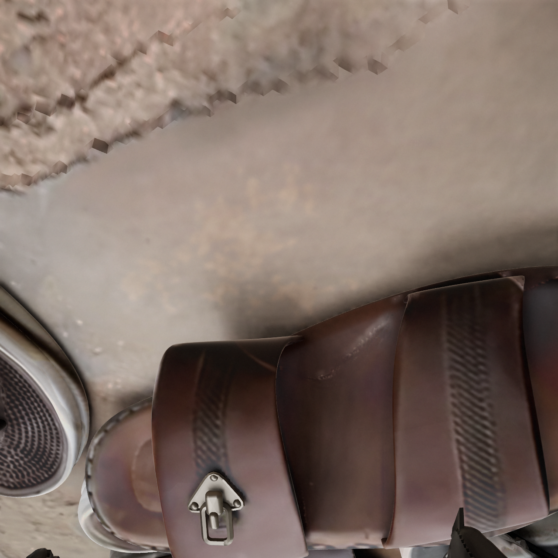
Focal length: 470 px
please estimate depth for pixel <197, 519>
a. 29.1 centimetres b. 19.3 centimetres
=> b
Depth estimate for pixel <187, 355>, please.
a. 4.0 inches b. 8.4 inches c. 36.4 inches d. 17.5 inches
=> b
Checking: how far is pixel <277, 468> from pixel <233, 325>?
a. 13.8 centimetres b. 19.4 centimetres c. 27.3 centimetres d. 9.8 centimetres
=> d
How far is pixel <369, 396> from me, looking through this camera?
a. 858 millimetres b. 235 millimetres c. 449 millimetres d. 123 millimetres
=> b
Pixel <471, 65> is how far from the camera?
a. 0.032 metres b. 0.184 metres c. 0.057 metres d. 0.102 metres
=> b
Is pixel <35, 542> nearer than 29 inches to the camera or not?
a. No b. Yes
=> b
